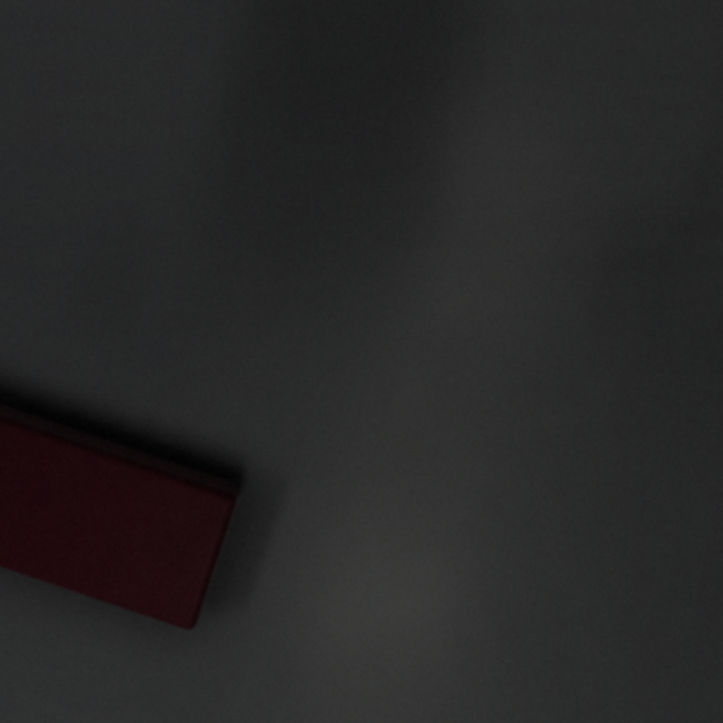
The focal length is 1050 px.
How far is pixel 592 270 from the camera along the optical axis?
5.40 inches

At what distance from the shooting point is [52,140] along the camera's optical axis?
138 mm

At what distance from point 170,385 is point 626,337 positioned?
0.201 feet

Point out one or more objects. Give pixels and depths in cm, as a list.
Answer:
- dark pink domino [95,510]: 13.7 cm

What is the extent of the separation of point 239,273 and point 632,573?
6.7 cm

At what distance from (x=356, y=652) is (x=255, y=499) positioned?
0.03m

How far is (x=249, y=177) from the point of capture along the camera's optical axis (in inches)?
5.41

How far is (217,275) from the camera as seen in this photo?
0.457 feet

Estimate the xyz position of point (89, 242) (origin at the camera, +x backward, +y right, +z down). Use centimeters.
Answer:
(-13.9, -3.6, -1.6)

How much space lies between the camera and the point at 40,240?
0.14m

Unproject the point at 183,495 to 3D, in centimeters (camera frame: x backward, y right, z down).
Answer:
(-13.6, -2.3, 1.7)

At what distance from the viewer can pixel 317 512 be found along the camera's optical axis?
0.470 ft

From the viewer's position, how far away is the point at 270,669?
14.7 cm

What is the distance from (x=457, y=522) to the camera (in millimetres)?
143

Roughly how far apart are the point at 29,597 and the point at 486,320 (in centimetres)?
7.4
